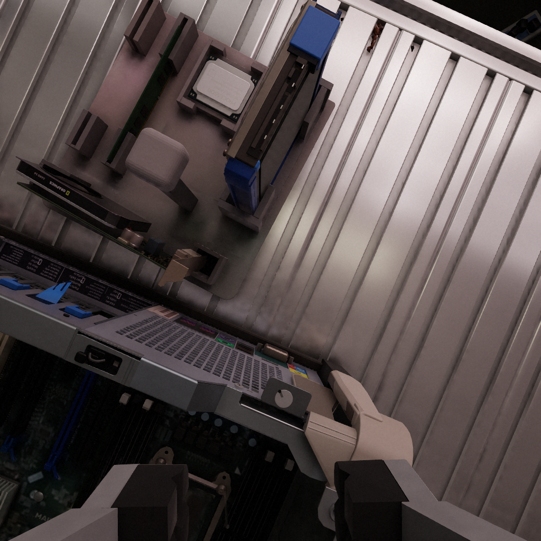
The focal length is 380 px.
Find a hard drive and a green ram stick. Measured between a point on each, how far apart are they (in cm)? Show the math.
Hard drive: at (312, 41), depth ~ 21.4 cm
Green ram stick: at (155, 82), depth ~ 34.4 cm
Offset in the image plane ~ 13.3 cm
Depth offset = 34.4 - 21.4 = 13.0 cm
Distance = sqrt(offset in the image plane**2 + depth offset**2) = sqrt(13.3**2 + 13.0**2) = 18.6 cm
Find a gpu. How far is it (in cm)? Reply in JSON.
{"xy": [78, 202], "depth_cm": 28.8}
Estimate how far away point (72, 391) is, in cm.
34.5
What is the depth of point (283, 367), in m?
0.316
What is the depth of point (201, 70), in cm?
36.0
